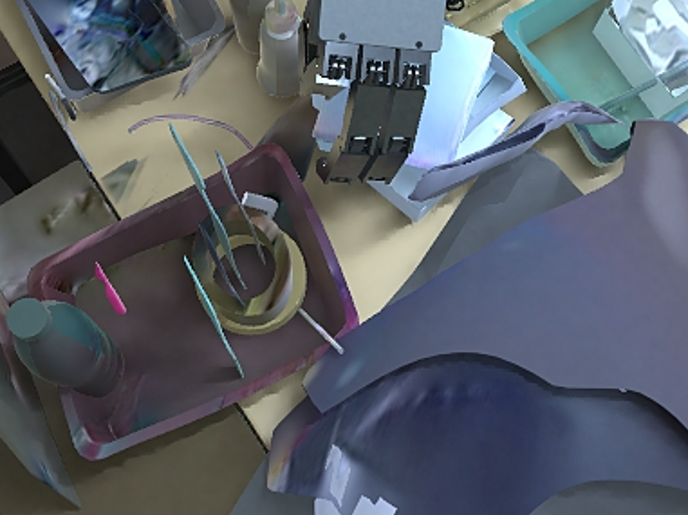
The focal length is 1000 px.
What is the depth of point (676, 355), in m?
0.81
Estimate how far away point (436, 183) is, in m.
0.84
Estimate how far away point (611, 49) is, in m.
0.98
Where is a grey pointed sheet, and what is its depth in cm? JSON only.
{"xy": [20, 407], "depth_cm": 86.2}
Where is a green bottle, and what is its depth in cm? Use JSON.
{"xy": [64, 346], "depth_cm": 76.9}
